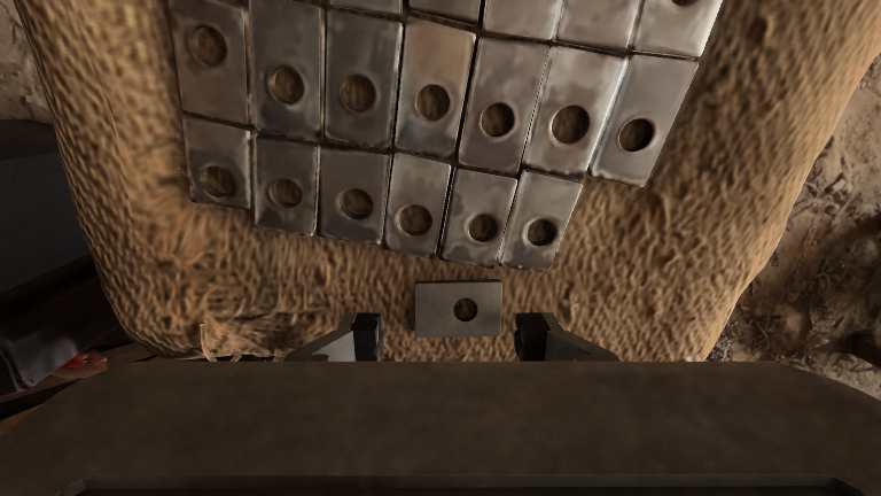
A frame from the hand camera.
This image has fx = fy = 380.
Q: Report the spot at [223, 257]'s offset above or below the gripper's aim line in the tool frame. I need it in centimeters. Reply in plain English.
A: Just 2.9 cm up.
Q: aim check on the metal plate at pixel [442, 296], tolerance 2.1 cm
A: yes
Q: how much left or right till im lined up with the spot at [387, 210]
I need it in centimeters. Reply in plain English.
A: For the spot at [387, 210]: 2.5 cm left.
Q: How far is the metal plate at pixel [442, 296] in front of your fingers, counting only the gripper's forward direction? I need it in centimeters. Reply in plain English.
A: That'd be 0.7 cm.
Q: Estimate the distance between the camera and the spot at [657, 225]. I need it in centimeters. Reply in plain English.
A: The depth is 15.2 cm.
Q: Can you see if the spot at [657, 225] is left of the fingertips?
A: no
Q: Approach-axis distance from fingertips to the spot at [387, 210], please. I need it in centimeters. Reply in plain English.
A: The spot at [387, 210] is 0.5 cm ahead.
